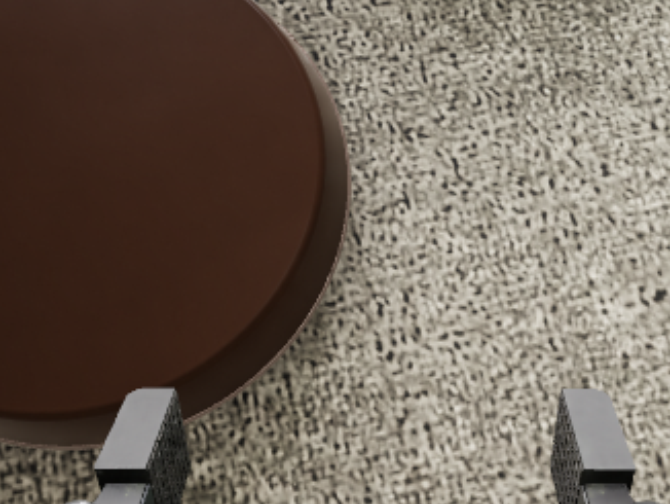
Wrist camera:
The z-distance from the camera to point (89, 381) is 21cm.
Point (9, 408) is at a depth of 20cm.
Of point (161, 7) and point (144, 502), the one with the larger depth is point (161, 7).
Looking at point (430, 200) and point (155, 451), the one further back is point (430, 200).
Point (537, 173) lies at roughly 24cm from the camera.
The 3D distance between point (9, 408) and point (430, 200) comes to 13cm.
